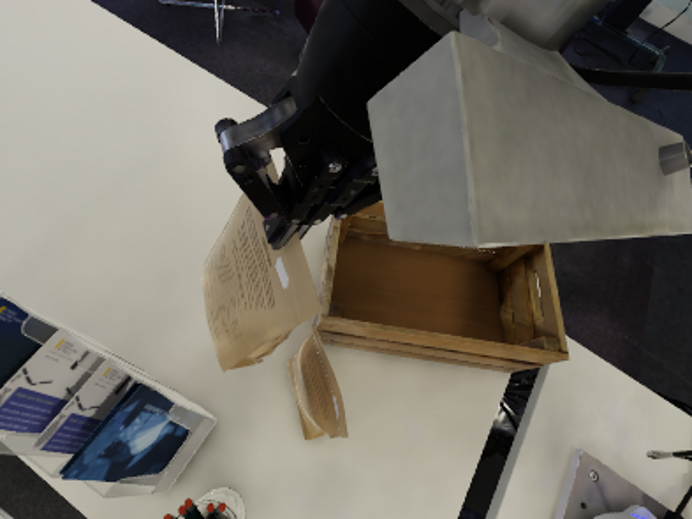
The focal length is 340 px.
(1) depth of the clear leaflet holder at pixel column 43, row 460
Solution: Approx. 31.6 cm
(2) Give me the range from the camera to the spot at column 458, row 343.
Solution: Approx. 48.5 cm
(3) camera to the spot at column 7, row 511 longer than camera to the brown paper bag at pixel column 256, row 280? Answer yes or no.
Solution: Yes
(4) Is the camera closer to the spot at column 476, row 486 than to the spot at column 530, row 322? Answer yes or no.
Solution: No
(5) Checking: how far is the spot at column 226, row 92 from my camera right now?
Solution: Approx. 78.0 cm
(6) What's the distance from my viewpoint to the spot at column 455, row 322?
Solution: Approx. 63.6 cm
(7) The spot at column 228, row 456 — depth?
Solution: Approx. 48.5 cm
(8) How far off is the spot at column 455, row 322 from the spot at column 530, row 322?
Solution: Approx. 11.9 cm
